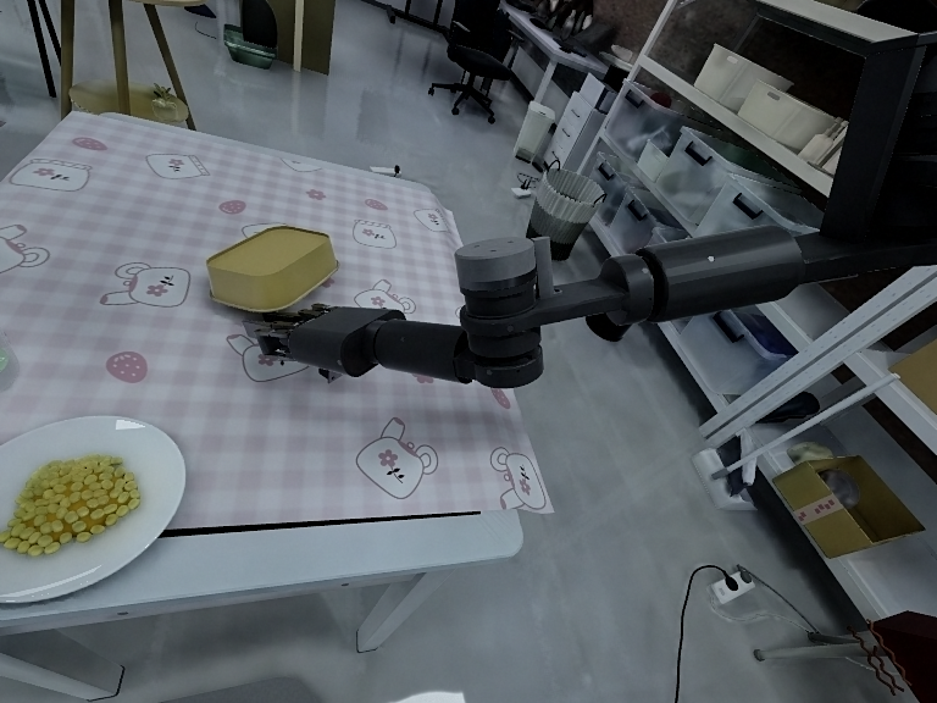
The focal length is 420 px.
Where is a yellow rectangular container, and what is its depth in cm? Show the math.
Pixel: (288, 258)
Opposite edges: (212, 300), (330, 241)
Apparent size = √((330 − 212)² + (300 − 241)²) = 132 px
Actual size ≈ 16.7 cm
Distance from the camera = focal length × actual size / apparent size = 420 × 16.7 / 132 = 53.1 cm
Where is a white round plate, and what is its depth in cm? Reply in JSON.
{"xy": [99, 437], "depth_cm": 38.7}
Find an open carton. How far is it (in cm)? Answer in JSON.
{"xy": [838, 527], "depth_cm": 139.2}
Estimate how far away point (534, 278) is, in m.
0.289
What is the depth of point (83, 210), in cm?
57.2
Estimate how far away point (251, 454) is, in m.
0.432
